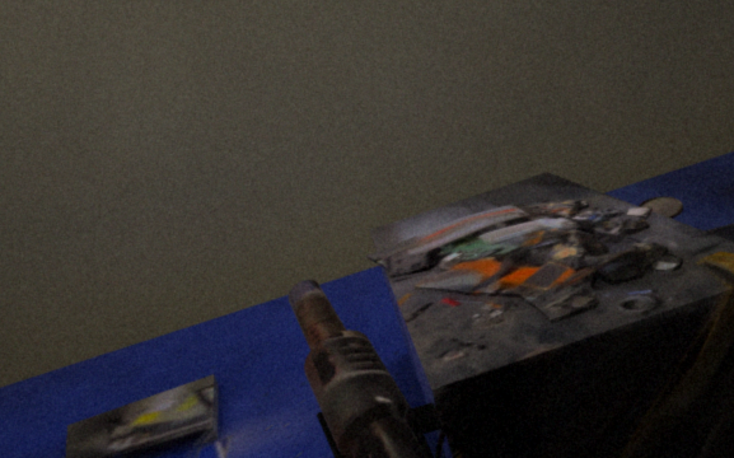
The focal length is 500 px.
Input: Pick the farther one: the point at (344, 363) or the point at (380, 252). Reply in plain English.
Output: Of the point at (344, 363) and the point at (380, 252), the more distant from the viewpoint is the point at (380, 252).
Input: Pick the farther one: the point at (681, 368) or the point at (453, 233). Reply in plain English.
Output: Of the point at (681, 368) and the point at (453, 233), the more distant from the viewpoint is the point at (453, 233).
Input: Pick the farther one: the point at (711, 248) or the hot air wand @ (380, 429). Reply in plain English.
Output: Of the point at (711, 248) and the hot air wand @ (380, 429), the more distant from the viewpoint is the point at (711, 248).
